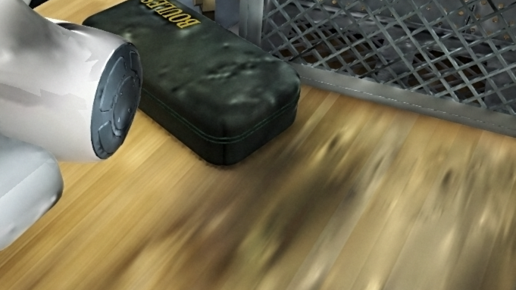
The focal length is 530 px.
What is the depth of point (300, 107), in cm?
73.2
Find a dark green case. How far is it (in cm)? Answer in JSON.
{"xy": [236, 102], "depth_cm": 61.8}
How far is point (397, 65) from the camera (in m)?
0.778
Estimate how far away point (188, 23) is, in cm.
74.4
